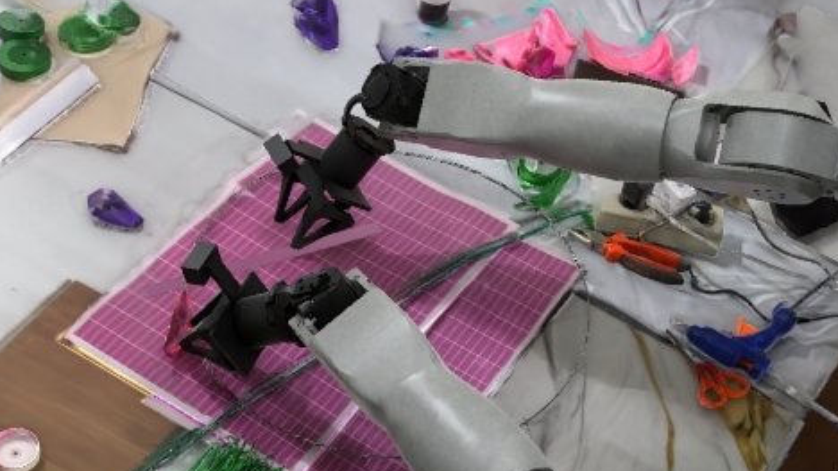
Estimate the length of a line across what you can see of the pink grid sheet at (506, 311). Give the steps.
Actual span ≈ 11.1 cm
Edge pixels: (469, 279), (535, 336)
Apparent span = √((535 - 469)² + (336 - 279)²) = 87 px
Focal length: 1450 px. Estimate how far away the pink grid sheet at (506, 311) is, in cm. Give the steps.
Distance = focal length × actual span / apparent span = 1450 × 11.1 / 87 = 185.0 cm
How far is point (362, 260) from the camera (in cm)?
179.1
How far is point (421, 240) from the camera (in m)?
1.81
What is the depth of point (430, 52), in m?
2.02
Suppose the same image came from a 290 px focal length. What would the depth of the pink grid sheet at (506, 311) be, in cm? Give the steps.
Distance = focal length × actual span / apparent span = 290 × 11.1 / 87 = 37.0 cm
